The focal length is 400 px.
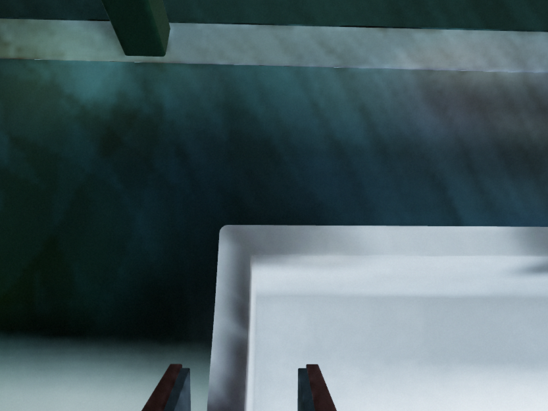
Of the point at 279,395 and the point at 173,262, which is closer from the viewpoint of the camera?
the point at 279,395

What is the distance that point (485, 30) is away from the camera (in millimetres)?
383

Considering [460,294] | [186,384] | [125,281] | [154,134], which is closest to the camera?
[186,384]

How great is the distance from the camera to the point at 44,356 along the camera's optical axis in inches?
10.28

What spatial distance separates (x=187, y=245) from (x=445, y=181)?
208 mm

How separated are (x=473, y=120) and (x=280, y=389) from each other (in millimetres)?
269

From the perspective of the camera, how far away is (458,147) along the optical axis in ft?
1.086

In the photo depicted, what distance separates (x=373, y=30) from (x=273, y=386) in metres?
0.325

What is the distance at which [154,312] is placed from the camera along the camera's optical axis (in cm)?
27.4

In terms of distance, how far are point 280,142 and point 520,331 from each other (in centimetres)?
21.5

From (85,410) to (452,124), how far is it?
1.143 ft

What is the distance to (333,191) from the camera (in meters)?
0.313

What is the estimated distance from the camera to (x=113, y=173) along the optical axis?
316 millimetres

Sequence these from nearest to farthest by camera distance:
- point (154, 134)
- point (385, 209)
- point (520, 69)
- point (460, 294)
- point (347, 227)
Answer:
point (347, 227)
point (460, 294)
point (385, 209)
point (154, 134)
point (520, 69)

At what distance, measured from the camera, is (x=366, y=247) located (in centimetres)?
18.1

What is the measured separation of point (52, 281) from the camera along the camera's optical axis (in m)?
0.281

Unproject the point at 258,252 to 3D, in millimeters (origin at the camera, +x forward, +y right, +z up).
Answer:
(179, -7, -21)

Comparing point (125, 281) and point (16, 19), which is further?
point (16, 19)

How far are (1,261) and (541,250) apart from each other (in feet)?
1.107

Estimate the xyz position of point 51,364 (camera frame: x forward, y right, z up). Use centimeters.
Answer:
(25.9, -14.7, -10.5)

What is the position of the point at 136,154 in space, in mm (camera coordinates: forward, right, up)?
(324, -113, 42)

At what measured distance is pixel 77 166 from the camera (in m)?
0.319

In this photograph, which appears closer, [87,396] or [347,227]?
[347,227]
